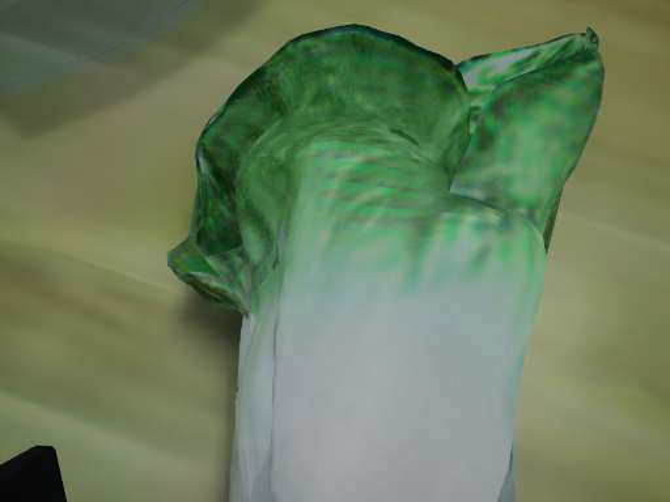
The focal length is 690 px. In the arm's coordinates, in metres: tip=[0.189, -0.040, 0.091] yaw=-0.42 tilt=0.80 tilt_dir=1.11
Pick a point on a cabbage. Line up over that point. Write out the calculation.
Cabbage: at (422, 293)
Where the gripper would land: (353, 492)
Offset right in the picture ≈ 0.014 m
Offset up in the picture ≈ 0.045 m
Picture right, in the arm's axes = (cos(yaw), sin(yaw)) = (cos(-0.42), sin(-0.42)) = (0.913, -0.408)
Picture up, in the arm's axes = (-sin(yaw), cos(yaw)) = (0.408, 0.913)
Move = offset right × picture right + offset up × picture up = 0.014 × (0.913, -0.408) + 0.045 × (0.408, 0.913) = (0.031, 0.035) m
New position = tip + move = (0.189, -0.040) + (0.031, 0.035) = (0.220, -0.005) m
Length of the move = √(0.031² + 0.035²) = 0.047 m
Already lined up (within 0.02 m)? 0.047 ≥ 0.02, so no
